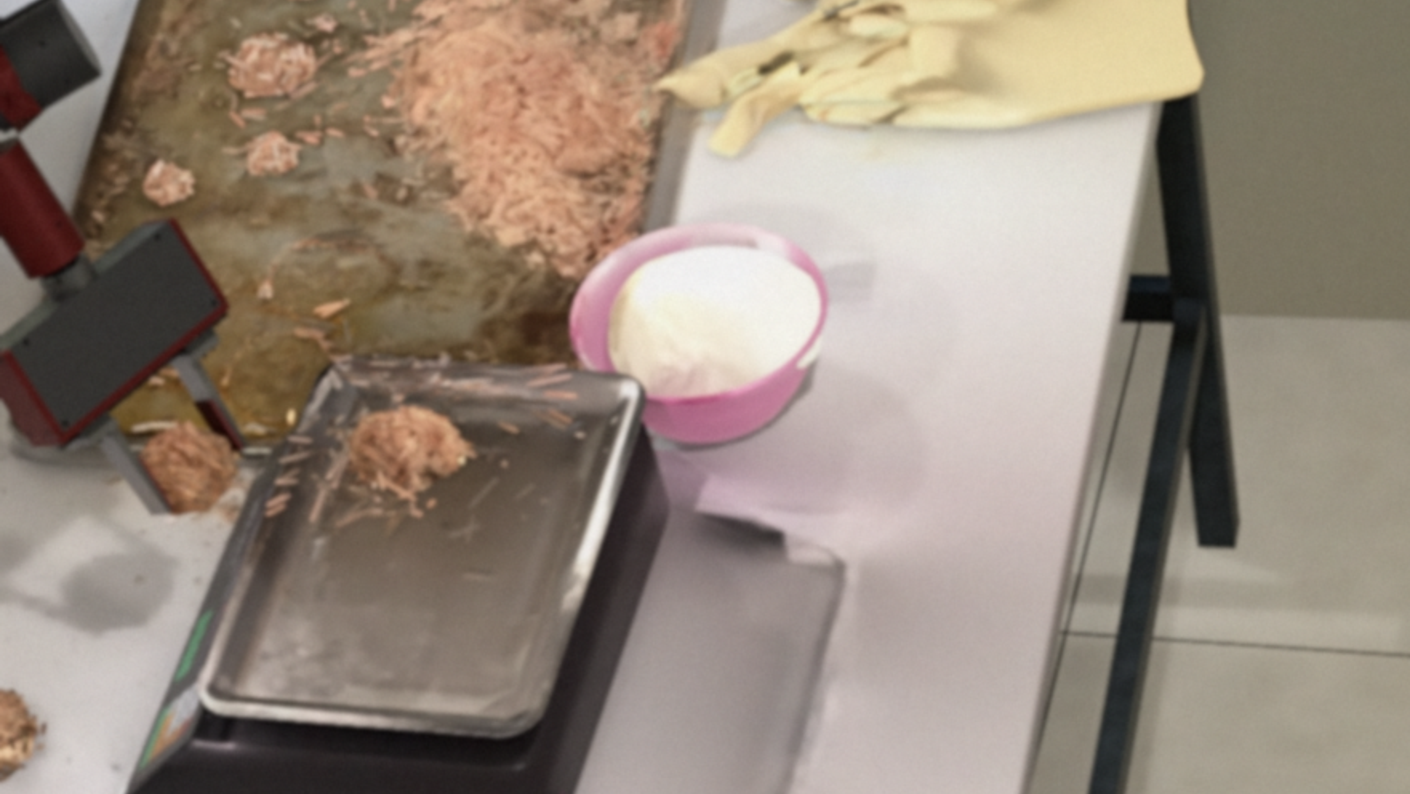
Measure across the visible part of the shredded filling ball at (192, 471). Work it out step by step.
True size ≈ 6.1 cm
Endpoints: (156, 435), (220, 499)
Size in the image = √((220 - 156)² + (499 - 435)²) = 91 px
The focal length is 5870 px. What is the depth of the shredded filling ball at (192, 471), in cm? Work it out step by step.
Depth = focal length × true size / size in the image = 5870 × 6.1 / 91 = 393.5 cm
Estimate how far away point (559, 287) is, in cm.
426.8
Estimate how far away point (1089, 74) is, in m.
4.336
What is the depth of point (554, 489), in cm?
397.1
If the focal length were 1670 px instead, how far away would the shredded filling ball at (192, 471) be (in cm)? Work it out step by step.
Depth = focal length × true size / size in the image = 1670 × 6.1 / 91 = 111.9 cm
